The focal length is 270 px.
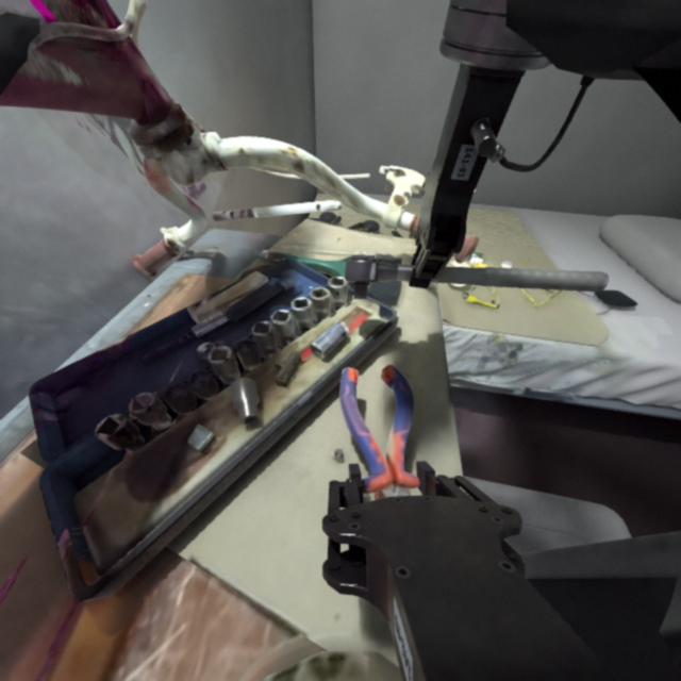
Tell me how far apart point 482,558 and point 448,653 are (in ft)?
0.128

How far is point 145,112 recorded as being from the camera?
19.0cm

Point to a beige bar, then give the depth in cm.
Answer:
[199, 316], 31.3 cm

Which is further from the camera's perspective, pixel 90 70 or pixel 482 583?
pixel 90 70

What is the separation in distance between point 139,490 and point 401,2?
1.810m

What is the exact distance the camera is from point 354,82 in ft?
4.258

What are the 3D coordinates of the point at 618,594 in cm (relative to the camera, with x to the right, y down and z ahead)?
(31.7, 28.9, 30.2)

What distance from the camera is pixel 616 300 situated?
946 mm

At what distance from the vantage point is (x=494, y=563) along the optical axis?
9.2cm

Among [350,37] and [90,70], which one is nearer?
[90,70]

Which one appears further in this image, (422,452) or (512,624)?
(422,452)

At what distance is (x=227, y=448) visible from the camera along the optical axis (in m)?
0.217

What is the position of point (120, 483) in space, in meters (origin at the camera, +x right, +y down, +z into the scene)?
(-0.163, 0.106, 0.197)

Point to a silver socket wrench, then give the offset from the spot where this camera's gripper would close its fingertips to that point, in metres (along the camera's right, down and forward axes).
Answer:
(555, 279), offset (0.152, -0.148, 0.040)

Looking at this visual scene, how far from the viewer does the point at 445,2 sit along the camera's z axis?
42.73 inches

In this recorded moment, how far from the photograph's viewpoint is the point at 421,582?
8.4 cm

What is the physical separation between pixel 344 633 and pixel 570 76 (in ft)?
6.480

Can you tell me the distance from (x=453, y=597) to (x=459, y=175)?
200 mm

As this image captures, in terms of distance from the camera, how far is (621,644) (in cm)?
29.1
